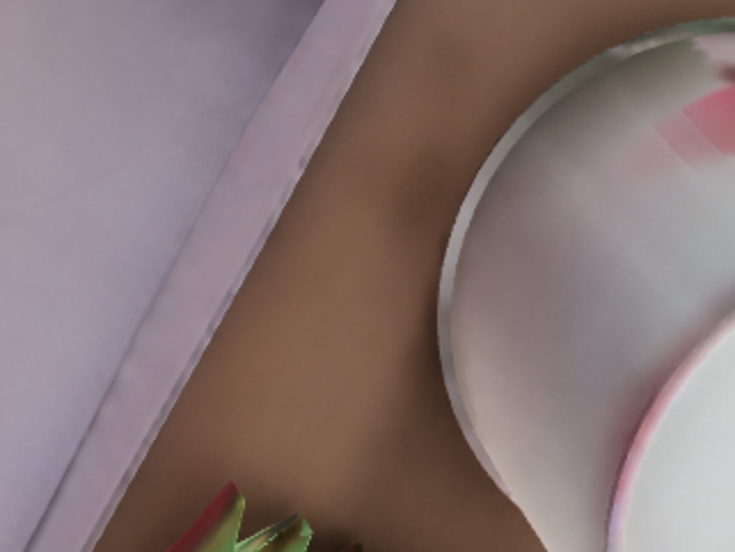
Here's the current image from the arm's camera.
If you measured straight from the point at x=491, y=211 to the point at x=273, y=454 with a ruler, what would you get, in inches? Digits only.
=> 1.9
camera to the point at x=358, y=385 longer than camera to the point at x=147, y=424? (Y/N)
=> Y
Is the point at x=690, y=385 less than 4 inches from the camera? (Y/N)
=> N
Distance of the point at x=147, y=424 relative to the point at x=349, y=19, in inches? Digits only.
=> 1.4
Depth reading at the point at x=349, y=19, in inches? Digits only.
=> 4.7
